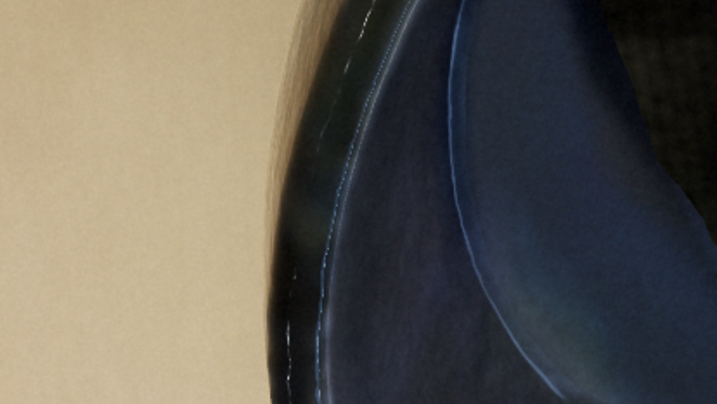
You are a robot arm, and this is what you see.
### What's the length of the vector from pixel (655, 293) to pixel (610, 94), in centimetres? Tell me briefly.
Around 3.2 cm, point to point.

### How far off is pixel (610, 94) from whoever took this picture, in centimetres? Tell me briefly.
I'd estimate 15.9 cm.

### So which is further, pixel (155, 347) or pixel (506, 349)? Tell me briefly.
It's pixel (155, 347).

### Identify whichever of pixel (319, 370) and pixel (593, 108) lies farther from the camera. Tell me briefly.
It's pixel (593, 108).

### Determine the distance from pixel (319, 370) to pixel (593, 108). In centimetres, please. Tell me briefly.
6.1 cm or so.

### I want to know how far pixel (655, 293) is from the camera. In centimetres, please. Tell me briefly.
Roughly 17.7 cm.

### Give me the range from the camera to pixel (394, 236). In centimetres, please. Tell me briefly.
Its depth is about 14.3 cm.

